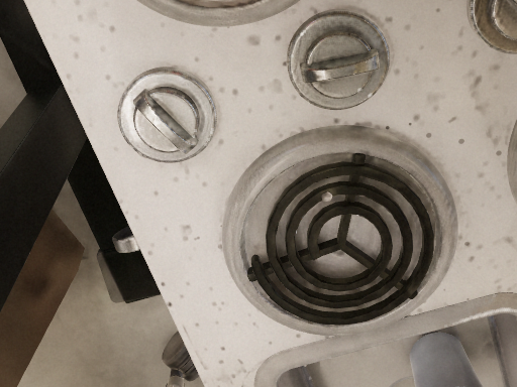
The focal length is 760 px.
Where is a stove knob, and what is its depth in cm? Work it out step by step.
Position in the image: (179, 127)
Endpoints: (133, 120), (199, 120)
Apparent size = 199 - 133 = 66 px
Actual size ≈ 3.5 cm
Depth = focal length · actual size / apparent size = 760 · 3.5 / 66 = 40.3 cm
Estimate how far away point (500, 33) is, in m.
0.386
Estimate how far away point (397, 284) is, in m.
0.441
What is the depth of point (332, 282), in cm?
43.6
